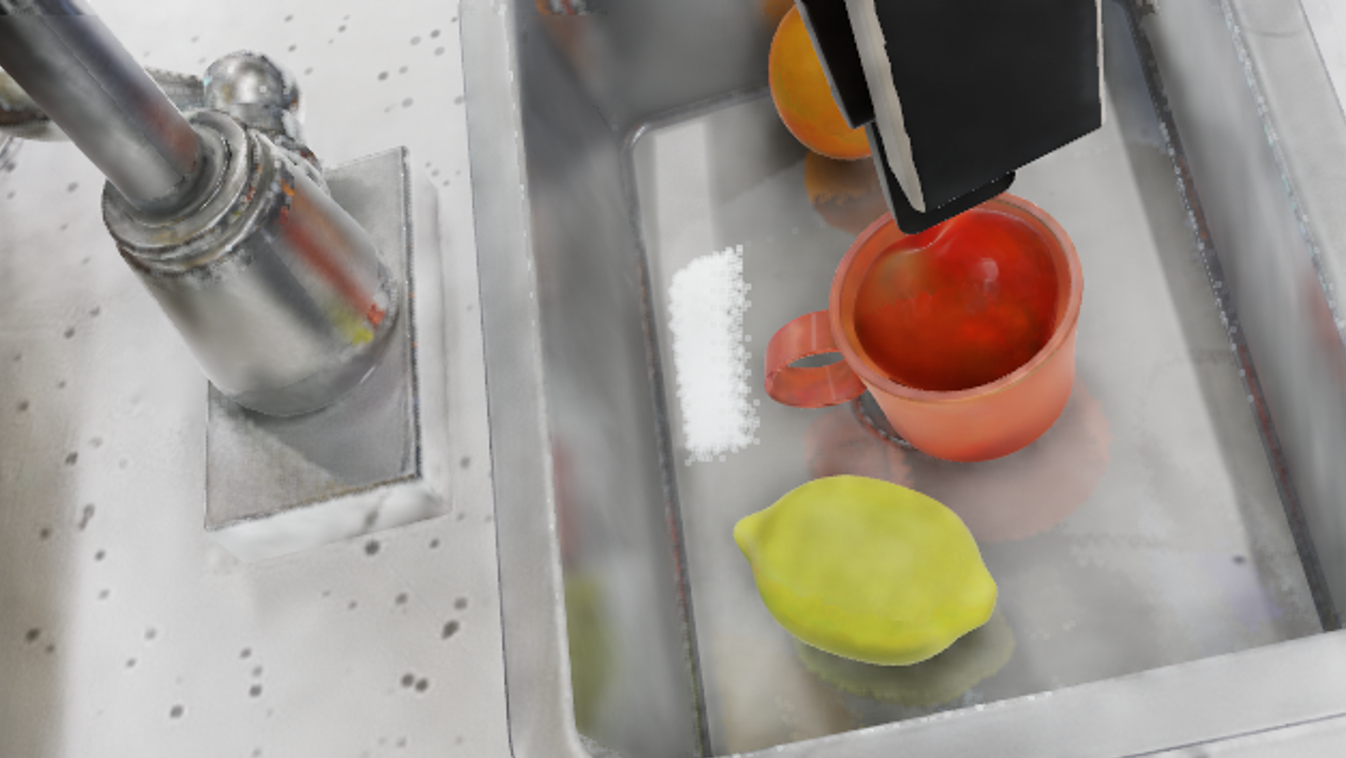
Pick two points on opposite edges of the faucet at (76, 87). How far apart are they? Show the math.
Real size ≈ 1.9 cm
Edges: (48, 115), (124, 43)
Size in pixels = √((124 - 48)² + (115 - 43)²) = 105 px
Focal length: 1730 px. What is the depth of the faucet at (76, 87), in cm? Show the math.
Distance = focal length × real size / size in pixels = 1730 × 1.9 / 105 = 31.3 cm
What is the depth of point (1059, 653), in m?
0.388
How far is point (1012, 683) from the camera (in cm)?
38.9
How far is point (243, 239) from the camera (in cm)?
33.7
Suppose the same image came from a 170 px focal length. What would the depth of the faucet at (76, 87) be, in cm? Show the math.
Distance = focal length × real size / size in pixels = 170 × 1.9 / 105 = 3.1 cm
